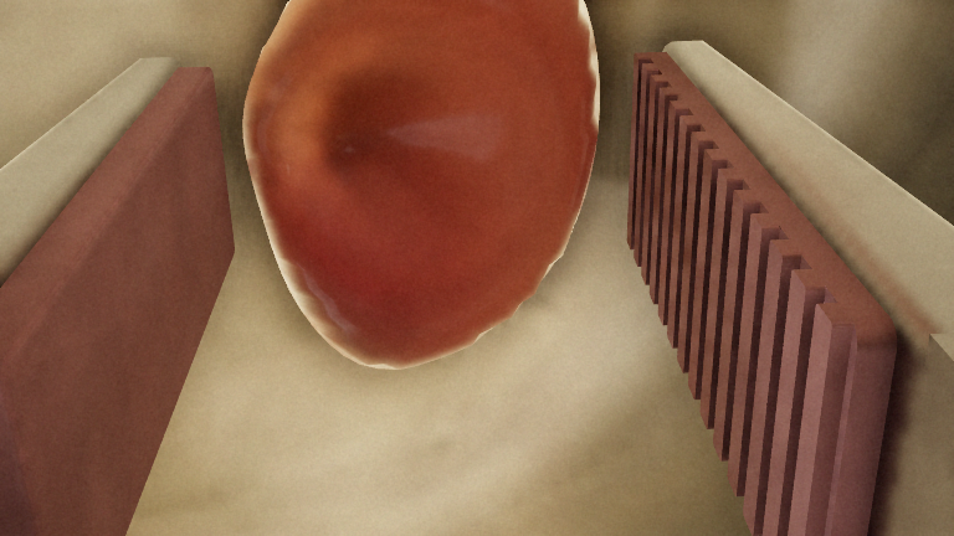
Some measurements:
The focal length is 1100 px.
The spot at pixel (650,377) lies roughly 4.6 cm from the fingertips.
In the gripper frame, the vertical correction needed to align with the spot at pixel (529,395) is 3.8 cm down.
Seen from the wrist camera, the spot at pixel (610,349) is offset from the fingertips by 2.2 cm right.
